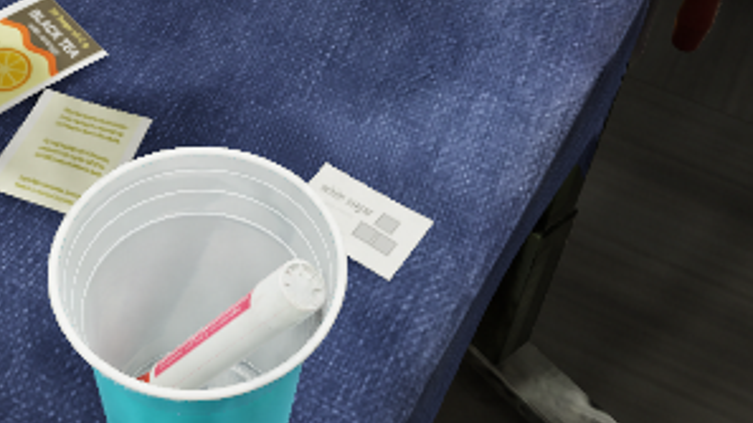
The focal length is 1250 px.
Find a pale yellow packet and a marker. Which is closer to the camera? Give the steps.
Pale yellow packet: pixel (69, 160), depth ≈ 57.5 cm
Marker: pixel (264, 317), depth ≈ 41.1 cm
Comparison: 41.1 < 57.5
Closer: marker
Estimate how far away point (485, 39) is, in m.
0.64
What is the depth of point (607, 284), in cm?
143.9
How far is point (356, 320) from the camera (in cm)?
53.1
